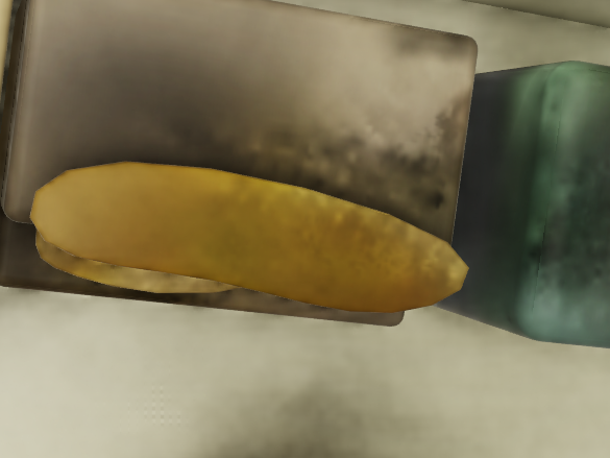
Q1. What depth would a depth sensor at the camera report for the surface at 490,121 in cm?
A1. Roughly 39.3 cm.

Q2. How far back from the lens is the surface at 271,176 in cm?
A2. Roughly 32.4 cm.

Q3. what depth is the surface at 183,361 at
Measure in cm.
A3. Roughly 43.9 cm.

